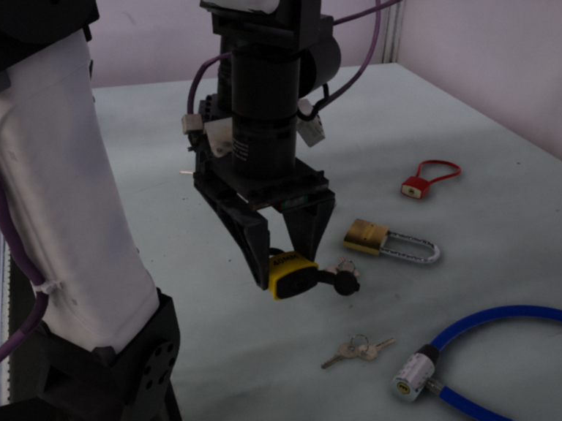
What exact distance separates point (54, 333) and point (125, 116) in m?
0.719

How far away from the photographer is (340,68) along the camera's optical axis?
51.92 inches

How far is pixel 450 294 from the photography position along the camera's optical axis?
647mm

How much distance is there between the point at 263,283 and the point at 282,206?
0.078m

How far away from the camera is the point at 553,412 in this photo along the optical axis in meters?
0.512

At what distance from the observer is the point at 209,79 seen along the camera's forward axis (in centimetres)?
122.1

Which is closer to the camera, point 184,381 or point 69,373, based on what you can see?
point 69,373

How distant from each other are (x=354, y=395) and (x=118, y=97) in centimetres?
79.8

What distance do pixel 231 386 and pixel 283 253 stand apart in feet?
0.428

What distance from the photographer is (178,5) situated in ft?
3.913

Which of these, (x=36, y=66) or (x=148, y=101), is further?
(x=148, y=101)

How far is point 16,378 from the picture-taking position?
20.63 inches

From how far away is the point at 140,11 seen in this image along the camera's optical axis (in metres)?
1.173

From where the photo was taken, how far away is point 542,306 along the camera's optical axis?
0.615 metres

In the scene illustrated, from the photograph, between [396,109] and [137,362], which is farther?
[396,109]

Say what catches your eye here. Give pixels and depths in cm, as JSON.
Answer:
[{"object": "brass padlock", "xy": [361, 238], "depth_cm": 70.9}, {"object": "silver keys", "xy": [347, 353], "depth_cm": 56.2}, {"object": "red cable padlock", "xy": [413, 183], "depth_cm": 82.3}, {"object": "blue cable lock", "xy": [406, 384], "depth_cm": 50.7}]

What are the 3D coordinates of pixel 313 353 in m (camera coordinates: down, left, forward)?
(0.140, -0.032, 0.565)

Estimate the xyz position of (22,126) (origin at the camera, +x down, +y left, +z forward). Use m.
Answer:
(-0.037, 0.113, 0.257)
